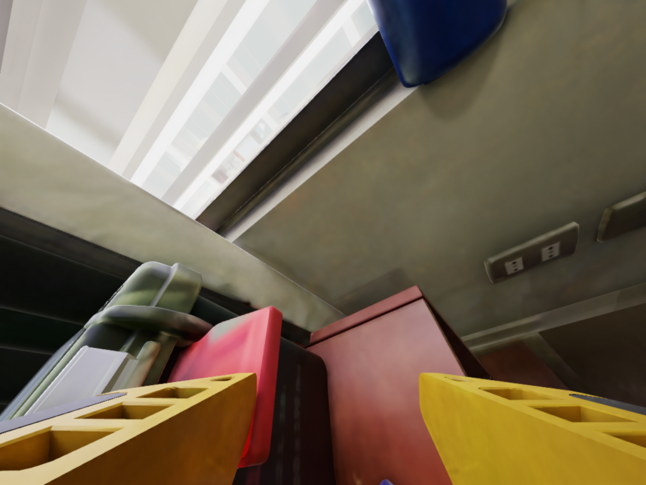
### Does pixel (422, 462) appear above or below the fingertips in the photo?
Below.

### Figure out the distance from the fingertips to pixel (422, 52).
0.21 m.

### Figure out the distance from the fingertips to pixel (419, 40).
0.21 m.

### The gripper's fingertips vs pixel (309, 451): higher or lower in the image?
Higher.

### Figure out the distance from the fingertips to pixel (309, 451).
0.13 m.

